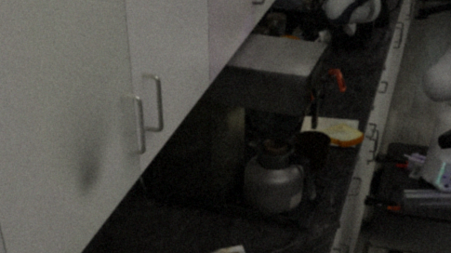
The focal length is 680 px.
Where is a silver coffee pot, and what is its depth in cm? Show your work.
Location: (285, 175)
Edge pixels: (244, 176), (313, 176)
Apparent size = 313 − 244 = 69 px
True size ≈ 18.7 cm
Depth = focal length × true size ÷ apparent size = 680 × 18.7 ÷ 69 = 184.3 cm
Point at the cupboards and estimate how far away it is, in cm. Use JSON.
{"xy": [236, 10], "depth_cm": 164.3}
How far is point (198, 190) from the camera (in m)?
1.885
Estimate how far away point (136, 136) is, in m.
1.173
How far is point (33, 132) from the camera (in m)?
0.855
